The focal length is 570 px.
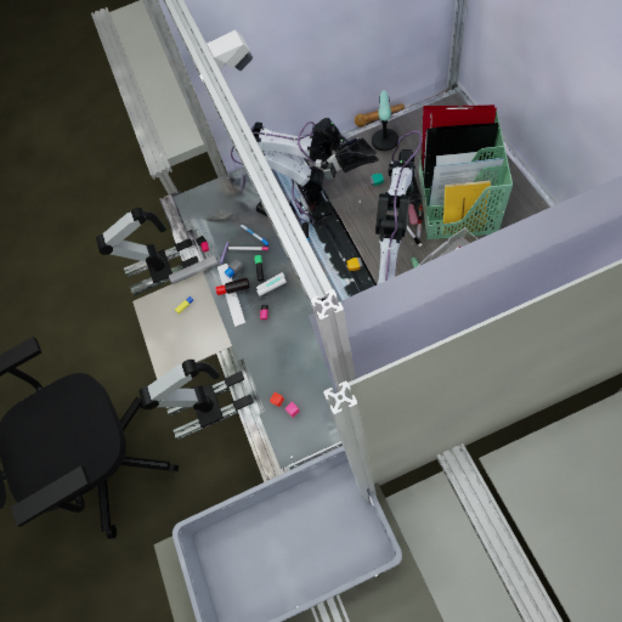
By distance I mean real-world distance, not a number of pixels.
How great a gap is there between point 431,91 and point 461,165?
0.781 meters

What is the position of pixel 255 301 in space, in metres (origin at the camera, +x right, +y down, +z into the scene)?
(-0.200, -0.033, 2.048)

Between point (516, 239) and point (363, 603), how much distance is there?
1.110 meters

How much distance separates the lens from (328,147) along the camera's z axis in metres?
1.924

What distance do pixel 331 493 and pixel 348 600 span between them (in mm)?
292

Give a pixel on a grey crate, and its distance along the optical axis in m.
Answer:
(267,565), 1.648 m

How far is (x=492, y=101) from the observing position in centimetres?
221.3

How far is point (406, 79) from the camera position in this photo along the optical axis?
232.6cm

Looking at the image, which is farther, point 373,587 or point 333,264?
point 333,264

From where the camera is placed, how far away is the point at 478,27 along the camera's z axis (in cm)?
209.2

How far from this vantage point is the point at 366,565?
1612mm

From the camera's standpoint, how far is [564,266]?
49.41 inches

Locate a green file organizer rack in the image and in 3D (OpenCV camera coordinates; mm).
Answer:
(503, 179), at (646, -442, 1896)

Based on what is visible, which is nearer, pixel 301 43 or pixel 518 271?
pixel 518 271

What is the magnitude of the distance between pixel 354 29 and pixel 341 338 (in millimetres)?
1500

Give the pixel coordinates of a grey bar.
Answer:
(181, 273)

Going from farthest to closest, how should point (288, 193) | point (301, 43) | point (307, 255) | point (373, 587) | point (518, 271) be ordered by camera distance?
1. point (288, 193)
2. point (301, 43)
3. point (373, 587)
4. point (518, 271)
5. point (307, 255)

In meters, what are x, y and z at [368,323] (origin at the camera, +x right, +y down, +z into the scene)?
(0.111, 0.024, 1.086)

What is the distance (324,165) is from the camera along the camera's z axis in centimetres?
182.1

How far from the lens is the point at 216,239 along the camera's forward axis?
2.196 meters
